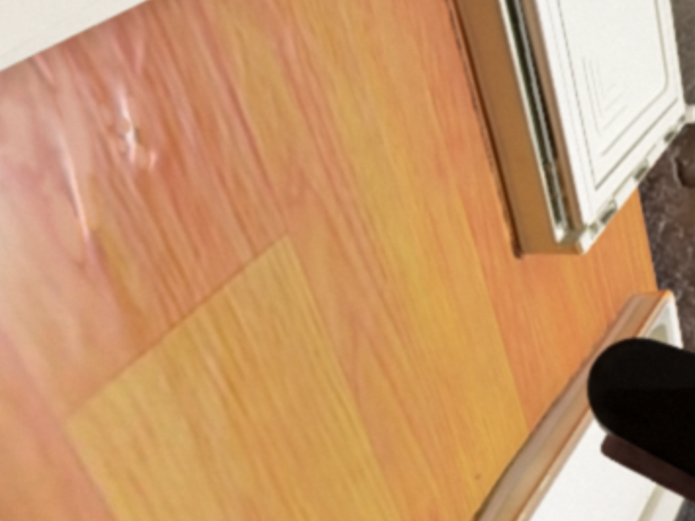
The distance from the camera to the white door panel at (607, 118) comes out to 56cm.
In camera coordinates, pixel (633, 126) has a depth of 59cm.
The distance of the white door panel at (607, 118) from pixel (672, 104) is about 11cm.
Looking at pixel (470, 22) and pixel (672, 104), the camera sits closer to pixel (470, 22).
